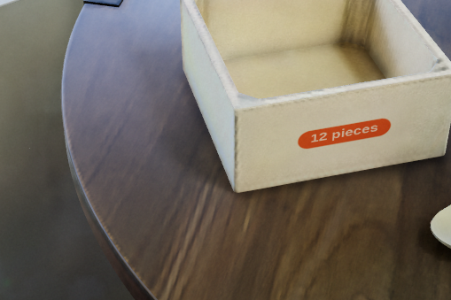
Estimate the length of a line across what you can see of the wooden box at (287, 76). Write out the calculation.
Physical size ≈ 15.3 cm
Edge pixels: (193, 94), (441, 49)
Size in pixels = √((441 - 193)² + (94 - 49)²) = 252 px
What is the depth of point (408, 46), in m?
0.576
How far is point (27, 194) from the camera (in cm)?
127.9
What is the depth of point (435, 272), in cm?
49.3
